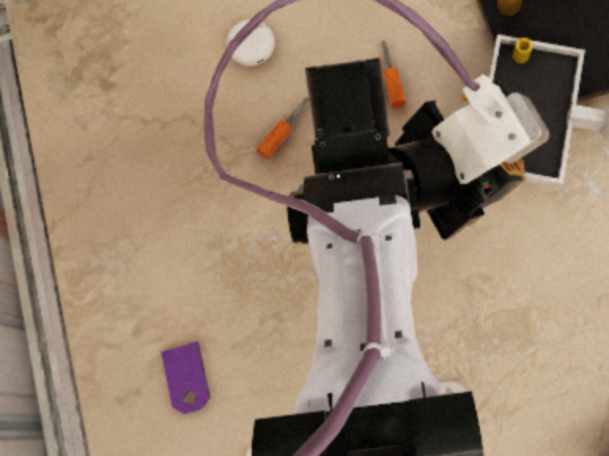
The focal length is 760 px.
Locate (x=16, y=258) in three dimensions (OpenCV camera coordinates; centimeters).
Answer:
(-30.5, 3.3, 84.5)

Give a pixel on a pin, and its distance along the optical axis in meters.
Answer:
(279,136), 0.770 meters

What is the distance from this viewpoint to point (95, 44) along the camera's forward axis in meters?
0.848

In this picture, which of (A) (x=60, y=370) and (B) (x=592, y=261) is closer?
(B) (x=592, y=261)

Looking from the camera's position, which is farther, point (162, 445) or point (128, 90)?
point (128, 90)

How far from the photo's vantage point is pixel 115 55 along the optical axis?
84.0 centimetres

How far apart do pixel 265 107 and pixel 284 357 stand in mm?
259

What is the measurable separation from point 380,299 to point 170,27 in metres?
0.570

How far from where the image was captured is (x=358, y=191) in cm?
47.2

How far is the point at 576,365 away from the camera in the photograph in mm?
682

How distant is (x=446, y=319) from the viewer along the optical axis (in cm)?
71.2

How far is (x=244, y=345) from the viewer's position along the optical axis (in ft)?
2.417

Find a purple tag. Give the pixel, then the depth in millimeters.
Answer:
(192, 375), 732 millimeters

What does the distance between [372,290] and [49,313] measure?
0.514 metres

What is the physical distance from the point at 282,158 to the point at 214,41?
0.155m

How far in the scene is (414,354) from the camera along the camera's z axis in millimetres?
336

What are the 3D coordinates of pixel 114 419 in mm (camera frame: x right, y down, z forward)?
(-178, 180, 738)

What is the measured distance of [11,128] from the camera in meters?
0.887

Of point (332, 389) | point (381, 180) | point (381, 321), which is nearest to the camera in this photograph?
point (332, 389)
